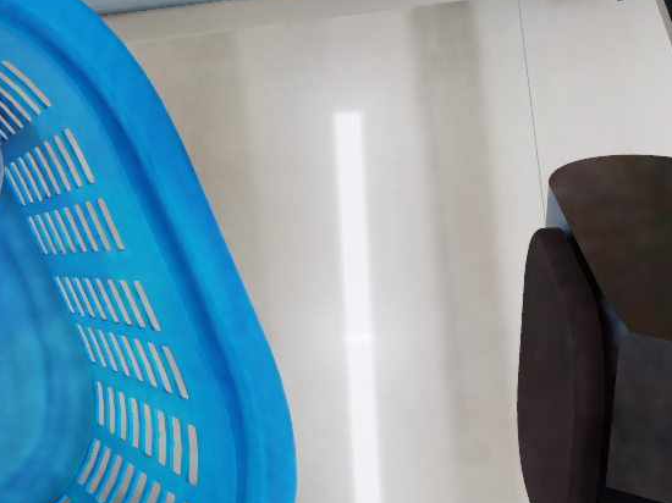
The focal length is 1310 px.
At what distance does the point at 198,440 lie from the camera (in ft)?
1.745

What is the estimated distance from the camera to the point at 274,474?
48.6cm

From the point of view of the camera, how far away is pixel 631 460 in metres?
0.113

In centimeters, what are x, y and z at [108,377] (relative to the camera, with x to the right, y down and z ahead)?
(-11.6, 6.4, 65.8)

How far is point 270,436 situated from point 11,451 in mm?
261

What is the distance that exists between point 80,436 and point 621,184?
59.7 centimetres

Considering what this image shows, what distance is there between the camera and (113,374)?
646 millimetres

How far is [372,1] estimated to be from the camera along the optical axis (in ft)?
3.317

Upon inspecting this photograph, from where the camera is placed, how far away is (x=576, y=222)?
0.430 feet

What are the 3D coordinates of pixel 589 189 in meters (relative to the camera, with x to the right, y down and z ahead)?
(0.027, -0.006, 0.140)

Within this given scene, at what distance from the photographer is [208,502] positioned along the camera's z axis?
20.42 inches

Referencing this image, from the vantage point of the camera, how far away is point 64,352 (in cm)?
70.2

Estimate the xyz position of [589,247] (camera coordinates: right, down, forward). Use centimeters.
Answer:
(2.4, 0.0, 12.5)

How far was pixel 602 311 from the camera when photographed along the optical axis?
11.5 cm
